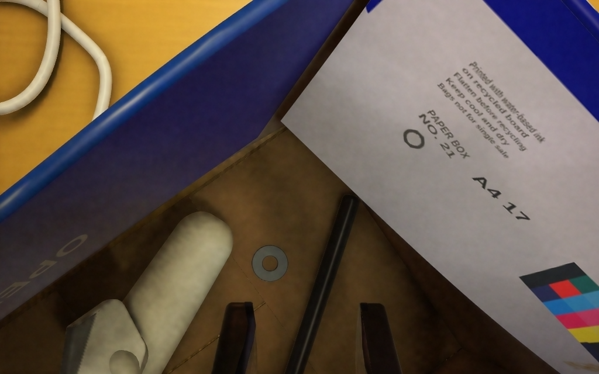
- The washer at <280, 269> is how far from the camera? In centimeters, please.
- Roughly 30.6 cm from the viewpoint.
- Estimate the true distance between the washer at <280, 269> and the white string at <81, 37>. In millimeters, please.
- Around 161 mm.
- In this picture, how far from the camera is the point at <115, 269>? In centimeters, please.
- Close to 30.0 cm.
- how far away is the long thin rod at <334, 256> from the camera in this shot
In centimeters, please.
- 30.1 cm.
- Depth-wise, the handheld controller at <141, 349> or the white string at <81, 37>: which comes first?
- Closer: the handheld controller
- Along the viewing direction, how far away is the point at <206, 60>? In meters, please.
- The point at <206, 60> sits about 0.082 m away.
